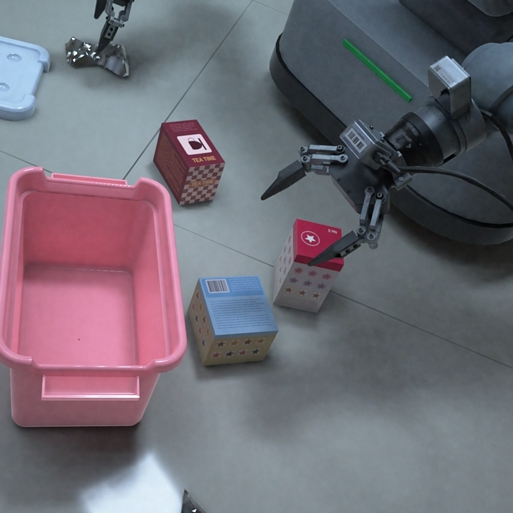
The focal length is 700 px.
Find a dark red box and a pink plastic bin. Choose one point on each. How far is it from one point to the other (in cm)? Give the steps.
Dark red box: at (192, 176), depth ≈ 103.7 cm
Pink plastic bin: at (104, 234), depth ≈ 90.0 cm
Gap across the image ≈ 13.6 cm
Depth gap = 103.7 − 90.0 = 13.7 cm
Total distance = √(gap across the image² + depth gap²) = √(13.6² + 13.7²) = 19.3 cm
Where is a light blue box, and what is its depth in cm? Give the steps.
Pixel: (244, 310)
Edges: (229, 276), (237, 362)
Apparent size = √((237 − 229)² + (362 − 276)²) = 86 px
Actual size ≈ 11.2 cm
Distance = focal length × actual size / apparent size = 700 × 11.2 / 86 = 91.2 cm
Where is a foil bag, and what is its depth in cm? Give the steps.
Pixel: (88, 52)
Edges: (65, 51), (127, 61)
Apparent size = √((127 − 65)² + (61 − 51)²) = 63 px
Actual size ≈ 11.0 cm
Distance = focal length × actual size / apparent size = 700 × 11.0 / 63 = 122.2 cm
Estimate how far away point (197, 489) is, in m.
0.780
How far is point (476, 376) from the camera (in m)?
1.015
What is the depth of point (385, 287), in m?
1.085
